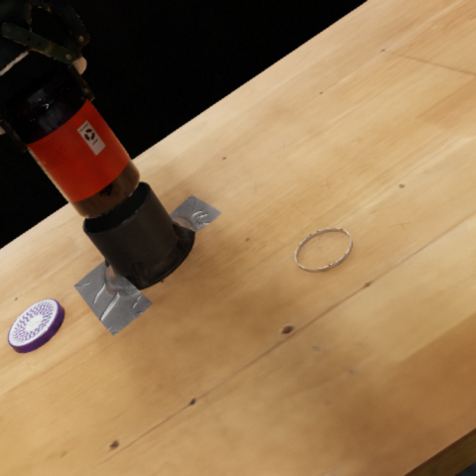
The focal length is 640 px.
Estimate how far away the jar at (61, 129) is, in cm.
60.2
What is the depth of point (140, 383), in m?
0.534
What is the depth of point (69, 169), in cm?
57.4
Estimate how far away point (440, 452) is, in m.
0.364
